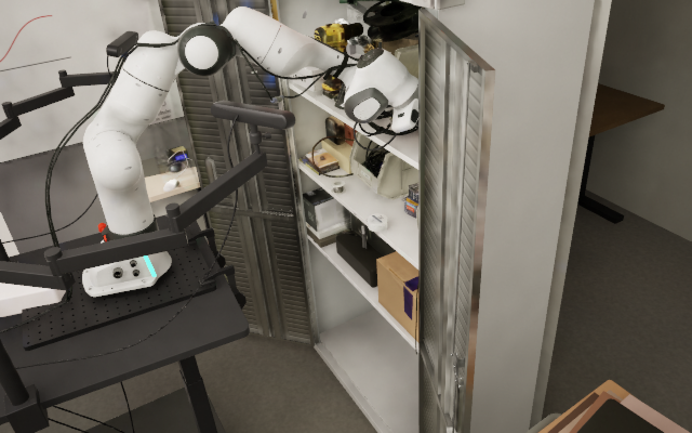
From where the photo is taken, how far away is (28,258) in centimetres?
165.7

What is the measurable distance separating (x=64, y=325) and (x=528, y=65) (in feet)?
4.129

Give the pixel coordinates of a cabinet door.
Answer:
(458, 160)

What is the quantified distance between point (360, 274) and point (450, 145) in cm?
108.7

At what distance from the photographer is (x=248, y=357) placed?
2734 millimetres

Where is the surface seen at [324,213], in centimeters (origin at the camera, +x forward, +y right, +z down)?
(228.8, -8.3, -1.1)

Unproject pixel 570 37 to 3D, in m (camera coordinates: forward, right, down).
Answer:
(1.391, 0.536, -0.427)

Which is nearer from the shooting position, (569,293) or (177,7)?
(177,7)

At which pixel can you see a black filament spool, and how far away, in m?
(385, 22), 1.818 m

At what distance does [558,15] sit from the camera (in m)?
1.340

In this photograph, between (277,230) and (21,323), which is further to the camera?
(277,230)

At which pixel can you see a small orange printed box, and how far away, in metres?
(322, 162), 2.150 metres

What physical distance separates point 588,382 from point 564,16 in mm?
1704

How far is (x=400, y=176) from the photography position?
1.934 metres

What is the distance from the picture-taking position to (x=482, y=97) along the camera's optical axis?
0.879 meters

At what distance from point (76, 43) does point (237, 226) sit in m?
0.962

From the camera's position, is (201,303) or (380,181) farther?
(380,181)

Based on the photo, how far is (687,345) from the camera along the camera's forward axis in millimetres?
2614

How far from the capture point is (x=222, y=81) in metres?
2.093

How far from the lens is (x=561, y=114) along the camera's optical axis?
149.8 cm
